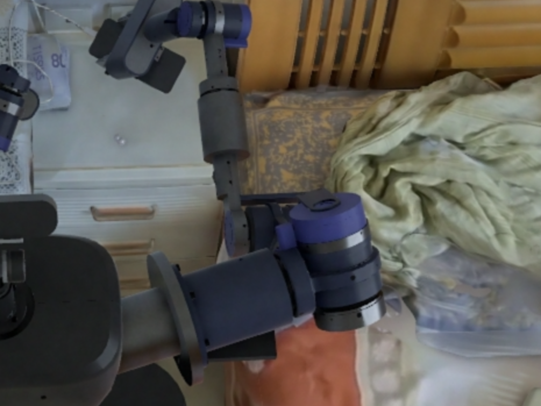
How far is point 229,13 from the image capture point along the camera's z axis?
2633mm

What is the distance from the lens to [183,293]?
2.08 metres

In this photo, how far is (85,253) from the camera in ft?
6.74

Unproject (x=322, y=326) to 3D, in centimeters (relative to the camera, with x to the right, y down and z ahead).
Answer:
(6.7, 15.8, 218.2)

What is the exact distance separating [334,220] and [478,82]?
3.273 feet

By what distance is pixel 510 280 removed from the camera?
3.03 metres

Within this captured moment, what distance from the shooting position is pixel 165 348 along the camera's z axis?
210.3 centimetres

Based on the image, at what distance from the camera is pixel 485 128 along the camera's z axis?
2909 millimetres

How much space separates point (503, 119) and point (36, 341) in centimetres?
118.3

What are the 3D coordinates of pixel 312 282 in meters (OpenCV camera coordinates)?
(0.052, 0.100, 2.142)

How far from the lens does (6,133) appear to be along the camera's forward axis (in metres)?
2.26

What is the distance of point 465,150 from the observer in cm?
291.3

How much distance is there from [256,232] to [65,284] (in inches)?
21.31

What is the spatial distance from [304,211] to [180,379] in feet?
4.13

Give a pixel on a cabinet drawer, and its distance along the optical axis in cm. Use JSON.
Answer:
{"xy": [87, 203], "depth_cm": 299.1}
